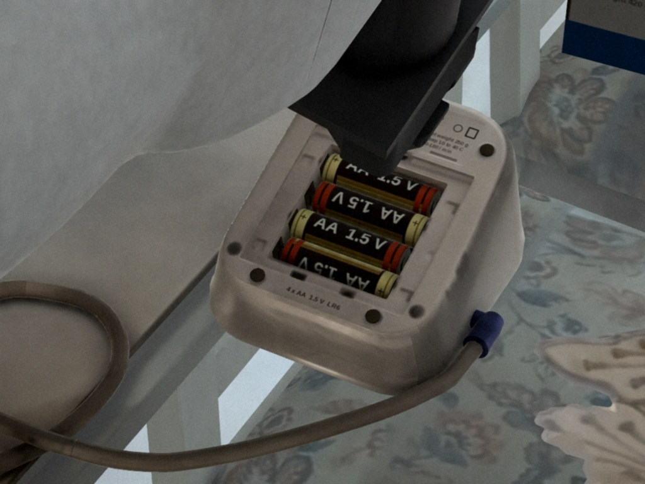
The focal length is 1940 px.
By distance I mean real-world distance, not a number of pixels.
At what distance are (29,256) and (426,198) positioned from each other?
0.18 meters

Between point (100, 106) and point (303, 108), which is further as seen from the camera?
point (303, 108)

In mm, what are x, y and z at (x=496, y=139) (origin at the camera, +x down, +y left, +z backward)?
(-42, -72, -805)

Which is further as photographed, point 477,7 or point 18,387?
point 18,387

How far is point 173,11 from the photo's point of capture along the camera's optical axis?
446mm

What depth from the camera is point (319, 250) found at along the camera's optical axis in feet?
2.59

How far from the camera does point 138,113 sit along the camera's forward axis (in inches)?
17.49

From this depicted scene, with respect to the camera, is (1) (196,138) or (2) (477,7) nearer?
(1) (196,138)

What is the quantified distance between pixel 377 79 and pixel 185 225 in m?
0.21

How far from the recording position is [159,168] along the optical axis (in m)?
0.89

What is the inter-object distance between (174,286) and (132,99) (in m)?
0.40

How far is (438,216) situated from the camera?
79.0 centimetres

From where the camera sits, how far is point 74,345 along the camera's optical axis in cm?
79.6

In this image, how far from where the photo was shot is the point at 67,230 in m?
0.85

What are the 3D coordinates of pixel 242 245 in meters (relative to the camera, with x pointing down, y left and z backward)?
(0.001, 0.032, -0.790)

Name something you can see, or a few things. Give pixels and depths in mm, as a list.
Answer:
- blue hose plug (484, 329): 787 mm
- grey air hose (62, 436): 733 mm

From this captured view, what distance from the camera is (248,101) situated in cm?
50.3

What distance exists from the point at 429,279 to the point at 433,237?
0.02m
